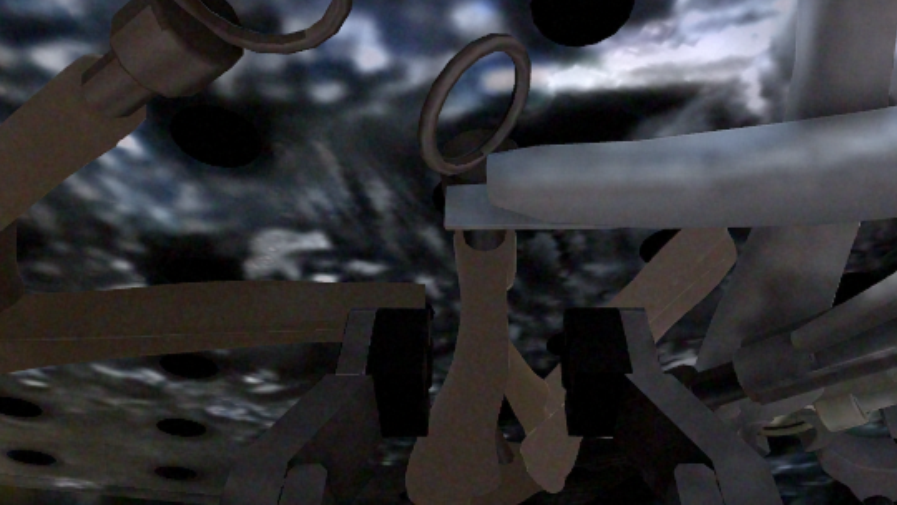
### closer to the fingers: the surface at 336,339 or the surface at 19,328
surface at 336,339

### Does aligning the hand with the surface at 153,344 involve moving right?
no

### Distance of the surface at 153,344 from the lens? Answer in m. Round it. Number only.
0.15

